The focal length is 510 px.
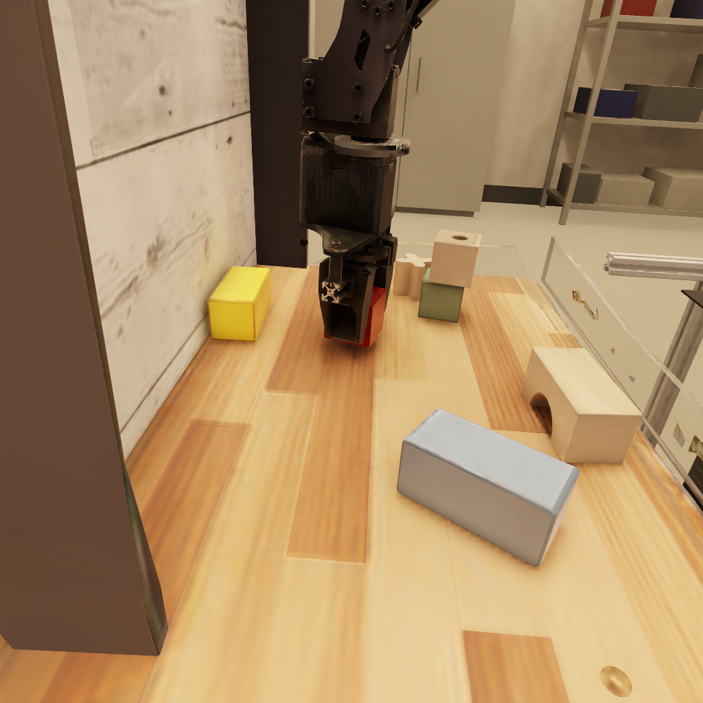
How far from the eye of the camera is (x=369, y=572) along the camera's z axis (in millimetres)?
181

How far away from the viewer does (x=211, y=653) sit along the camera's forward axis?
0.154m

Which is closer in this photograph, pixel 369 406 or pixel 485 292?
pixel 369 406

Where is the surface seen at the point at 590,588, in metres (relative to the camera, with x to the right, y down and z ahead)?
(0.084, 0.083, 0.180)

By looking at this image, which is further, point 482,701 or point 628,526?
point 628,526

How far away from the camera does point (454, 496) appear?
196 mm

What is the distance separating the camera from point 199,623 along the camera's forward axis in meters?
0.162

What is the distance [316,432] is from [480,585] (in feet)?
0.335

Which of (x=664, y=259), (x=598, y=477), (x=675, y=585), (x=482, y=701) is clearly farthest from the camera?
(x=664, y=259)

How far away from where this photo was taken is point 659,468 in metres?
0.238

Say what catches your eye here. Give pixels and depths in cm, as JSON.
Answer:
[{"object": "natural wood cube", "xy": [447, 257], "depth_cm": 33.9}, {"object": "yellow rectangular block", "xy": [247, 312], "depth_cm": 31.3}, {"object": "green cube", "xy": [434, 307], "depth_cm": 36.0}, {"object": "blue rectangular block", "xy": [472, 465], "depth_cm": 19.0}, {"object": "natural wood arch block", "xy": [605, 428], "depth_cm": 22.8}]

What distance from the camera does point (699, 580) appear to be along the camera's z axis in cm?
18.5

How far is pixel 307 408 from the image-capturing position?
0.265 meters

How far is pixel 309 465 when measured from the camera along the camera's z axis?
0.228m

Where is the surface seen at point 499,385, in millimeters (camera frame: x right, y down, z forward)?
(85, 20, 294)

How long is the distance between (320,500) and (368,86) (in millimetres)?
186

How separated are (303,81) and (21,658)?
246 mm
